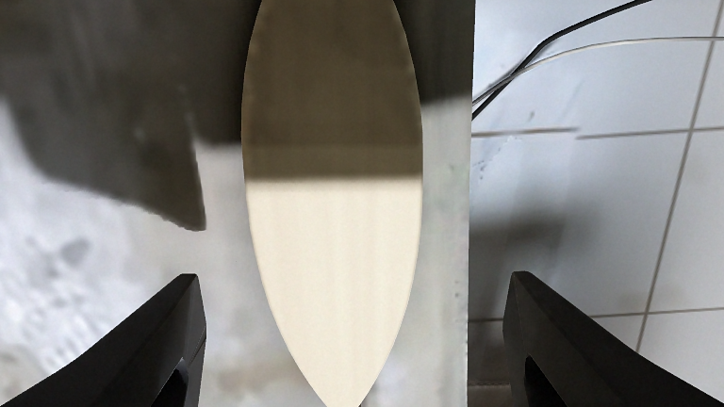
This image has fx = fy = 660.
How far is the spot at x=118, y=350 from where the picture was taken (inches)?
3.3 in.
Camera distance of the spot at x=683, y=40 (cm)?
74.5 cm.
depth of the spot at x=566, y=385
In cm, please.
8.8 cm.
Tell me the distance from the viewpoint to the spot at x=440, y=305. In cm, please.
15.5 cm.
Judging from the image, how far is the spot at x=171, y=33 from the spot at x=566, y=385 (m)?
0.081 m.
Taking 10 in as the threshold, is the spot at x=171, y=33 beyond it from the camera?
No.
